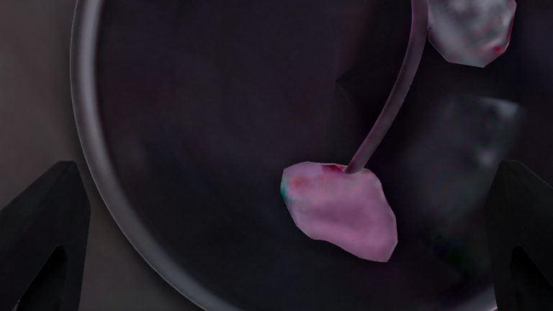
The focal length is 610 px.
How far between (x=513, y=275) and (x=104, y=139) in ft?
0.419

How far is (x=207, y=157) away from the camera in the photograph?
20.7 centimetres

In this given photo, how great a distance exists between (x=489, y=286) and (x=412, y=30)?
0.073 m

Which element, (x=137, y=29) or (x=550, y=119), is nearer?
(x=550, y=119)

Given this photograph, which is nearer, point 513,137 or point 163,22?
point 513,137

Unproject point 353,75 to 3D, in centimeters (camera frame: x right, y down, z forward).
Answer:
(2.4, -2.5, 19.2)

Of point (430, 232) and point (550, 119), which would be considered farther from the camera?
point (430, 232)

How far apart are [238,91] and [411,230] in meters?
0.072

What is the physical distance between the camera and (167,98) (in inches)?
7.99

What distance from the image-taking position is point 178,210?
0.642 ft

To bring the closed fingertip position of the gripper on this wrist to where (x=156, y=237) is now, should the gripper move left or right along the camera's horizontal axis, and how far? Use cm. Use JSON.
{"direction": "left", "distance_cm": 3.9}

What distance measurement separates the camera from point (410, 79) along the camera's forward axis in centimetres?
17.5

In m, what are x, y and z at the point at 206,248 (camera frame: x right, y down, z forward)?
(-0.022, 0.029, 0.192)

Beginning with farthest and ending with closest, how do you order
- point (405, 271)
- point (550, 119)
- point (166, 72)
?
point (166, 72), point (405, 271), point (550, 119)

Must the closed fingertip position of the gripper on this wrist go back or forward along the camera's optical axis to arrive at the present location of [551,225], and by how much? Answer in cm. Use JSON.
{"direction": "back", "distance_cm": 2.4}

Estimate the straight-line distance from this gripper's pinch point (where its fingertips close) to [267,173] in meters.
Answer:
0.094

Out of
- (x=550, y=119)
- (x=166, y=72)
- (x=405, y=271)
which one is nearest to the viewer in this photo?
(x=550, y=119)

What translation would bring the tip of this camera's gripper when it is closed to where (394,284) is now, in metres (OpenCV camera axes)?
(0.032, 0.032, 0.064)

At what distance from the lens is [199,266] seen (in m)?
0.188

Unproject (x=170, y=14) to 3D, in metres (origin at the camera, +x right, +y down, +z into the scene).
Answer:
(-0.034, -0.045, 0.195)

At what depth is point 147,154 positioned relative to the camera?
0.643 feet

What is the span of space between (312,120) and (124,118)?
0.060 m

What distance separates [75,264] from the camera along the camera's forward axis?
0.108 m

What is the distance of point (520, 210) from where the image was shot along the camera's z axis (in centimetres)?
9.9

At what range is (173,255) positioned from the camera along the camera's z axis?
18.7cm

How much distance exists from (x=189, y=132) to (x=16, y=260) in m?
0.123
